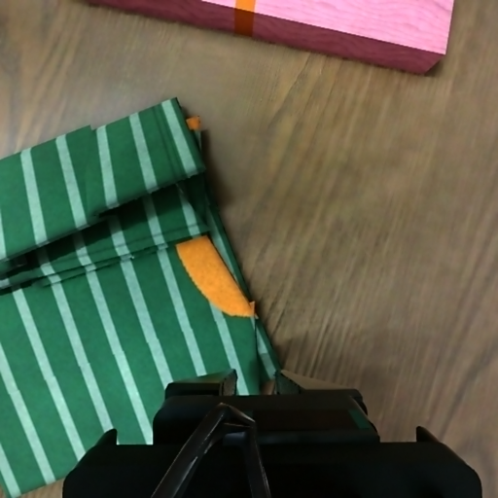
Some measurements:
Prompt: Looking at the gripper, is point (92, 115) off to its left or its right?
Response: left

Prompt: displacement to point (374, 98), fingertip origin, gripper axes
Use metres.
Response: right by 0.100 metres, up by 0.215 metres, forward by 0.025 metres

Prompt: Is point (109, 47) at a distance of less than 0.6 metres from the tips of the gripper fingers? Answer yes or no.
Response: yes

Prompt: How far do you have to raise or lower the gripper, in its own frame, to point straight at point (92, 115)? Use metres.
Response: up by 0.192 metres

